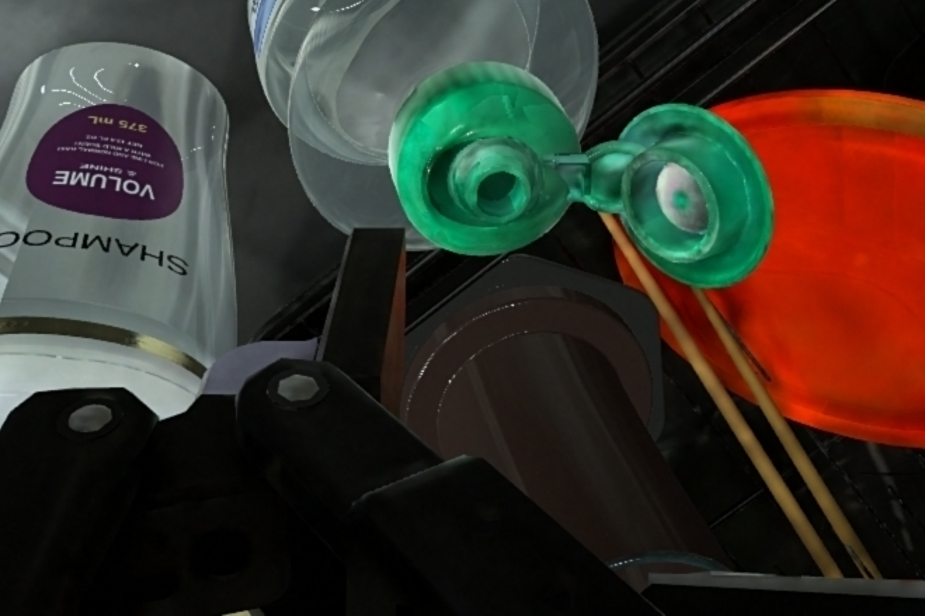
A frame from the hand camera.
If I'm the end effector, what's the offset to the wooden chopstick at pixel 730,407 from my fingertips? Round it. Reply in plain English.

3 inches right, 6 inches down and 8 inches forward to get there.

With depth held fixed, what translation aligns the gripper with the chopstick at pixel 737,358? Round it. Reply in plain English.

I'd say 3 inches right and 6 inches down.

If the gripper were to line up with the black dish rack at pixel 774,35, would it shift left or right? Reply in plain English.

Right, that's it.

